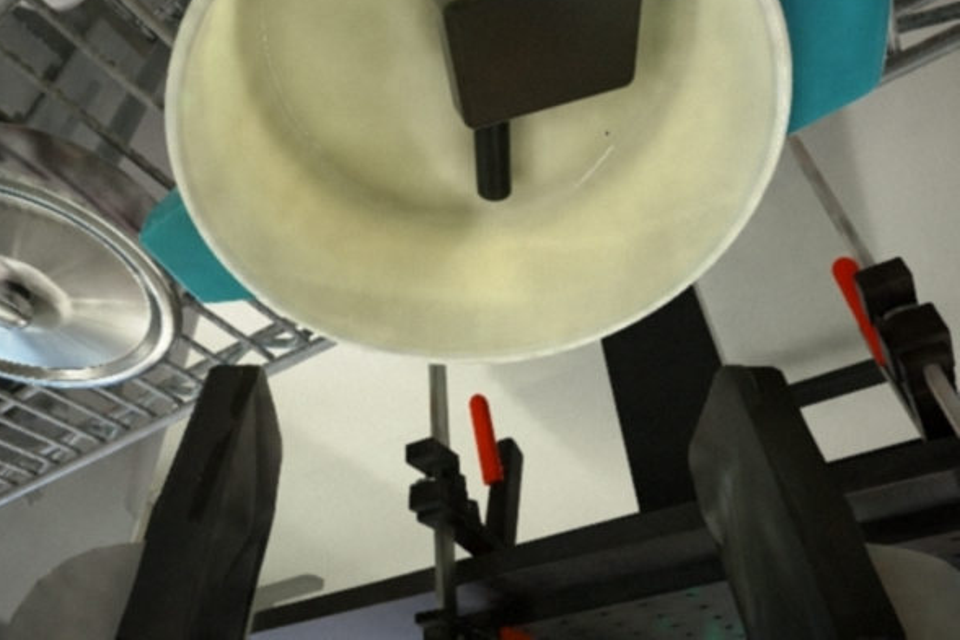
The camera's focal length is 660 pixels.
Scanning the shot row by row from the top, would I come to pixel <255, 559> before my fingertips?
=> no
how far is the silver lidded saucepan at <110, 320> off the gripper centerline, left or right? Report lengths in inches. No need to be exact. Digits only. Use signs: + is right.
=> -4
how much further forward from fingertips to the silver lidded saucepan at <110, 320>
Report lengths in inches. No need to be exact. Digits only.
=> 4
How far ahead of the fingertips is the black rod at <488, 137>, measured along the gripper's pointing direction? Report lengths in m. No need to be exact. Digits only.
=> 0.10
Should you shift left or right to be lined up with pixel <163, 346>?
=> left
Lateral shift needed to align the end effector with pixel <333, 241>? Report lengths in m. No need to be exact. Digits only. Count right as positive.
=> -0.04
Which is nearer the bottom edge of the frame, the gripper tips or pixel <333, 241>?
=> the gripper tips
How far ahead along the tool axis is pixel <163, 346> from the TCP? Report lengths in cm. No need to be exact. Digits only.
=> 9
